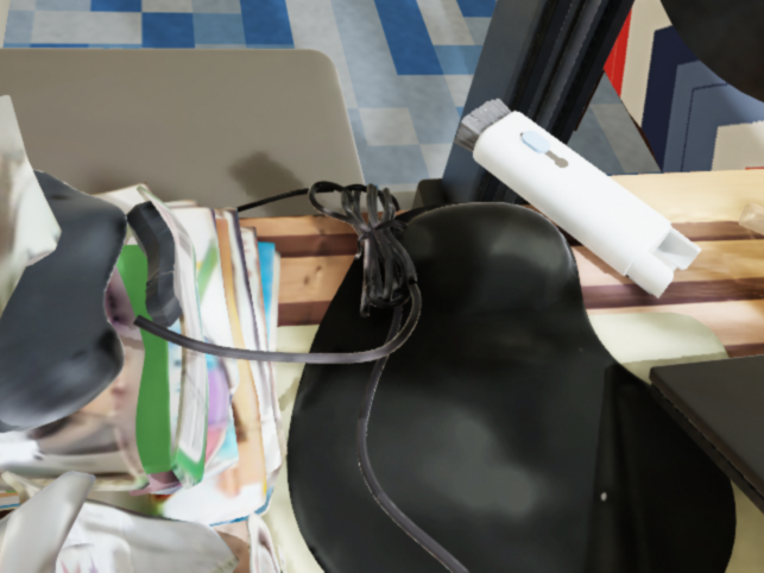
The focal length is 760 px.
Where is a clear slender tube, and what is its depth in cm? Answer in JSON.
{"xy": [758, 214], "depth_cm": 41.8}
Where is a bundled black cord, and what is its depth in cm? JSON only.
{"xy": [382, 235], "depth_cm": 34.9}
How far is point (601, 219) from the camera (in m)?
0.381
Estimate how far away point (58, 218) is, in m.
0.259
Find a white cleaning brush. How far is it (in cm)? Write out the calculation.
Location: (578, 195)
Edge pixels: (468, 114), (674, 269)
Size in pixels = sqrt((674 - 468)**2 + (269 - 114)**2) = 258 px
Real size ~ 13.7 cm
Distance from the camera = focal length * real size / size in pixels = 760 * 13.7 / 258 = 40.4 cm
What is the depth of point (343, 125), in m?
0.712
